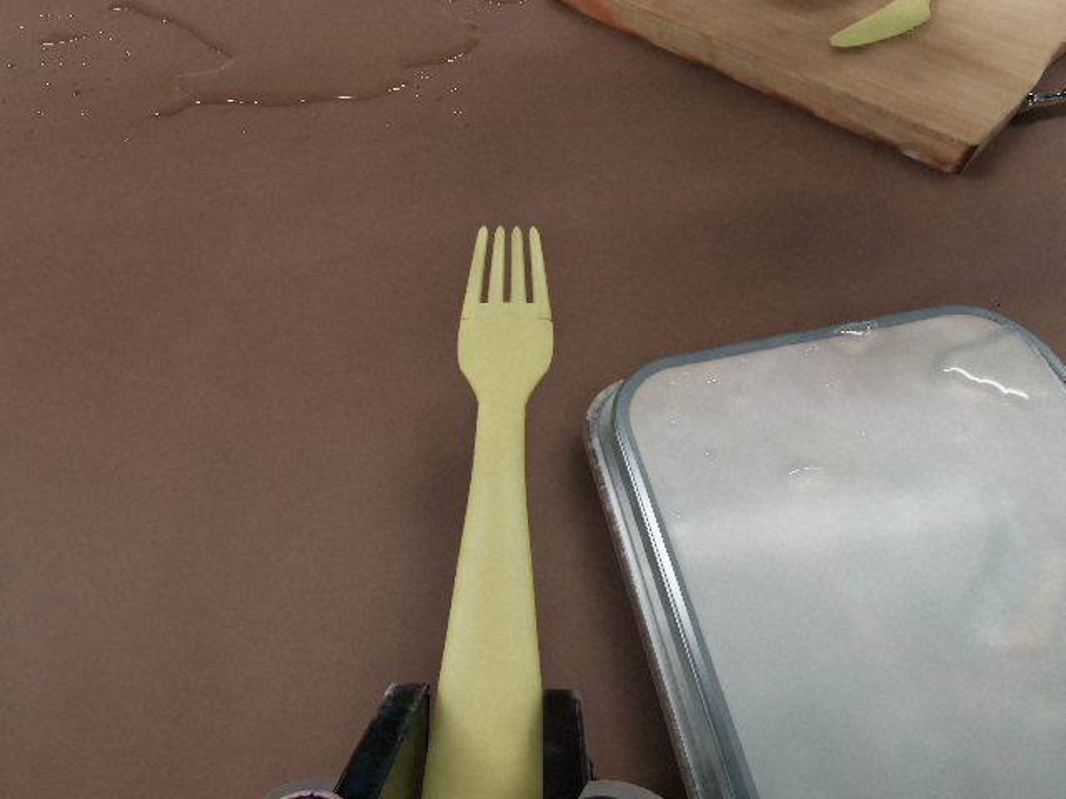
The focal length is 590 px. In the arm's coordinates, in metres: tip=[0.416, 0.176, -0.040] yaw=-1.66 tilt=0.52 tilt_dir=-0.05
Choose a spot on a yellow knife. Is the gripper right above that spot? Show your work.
Yellow knife: at (856, 34)
Where the gripper would land: (507, 756)
Offset right in the image ≈ 0.184 m
Offset up in the image ≈ 0.335 m
Image right, in the arm's axes = (cos(yaw), sin(yaw)) = (cos(-1.66), sin(-1.66)) = (-0.089, -0.996)
Image up, in the arm's axes = (-sin(yaw), cos(yaw)) = (0.996, -0.089)
Move = offset right * image right + offset up * image up = 0.184 * (-0.089, -0.996) + 0.335 * (0.996, -0.089) = (0.317, -0.213) m
New position = tip + move = (0.416, 0.176) + (0.317, -0.213) = (0.733, -0.037) m
Distance to move = sqrt(0.317^2 + (-0.213)^2) = 0.382 m
Lined up (within 0.02 m)? 0.382 >= 0.02, so no
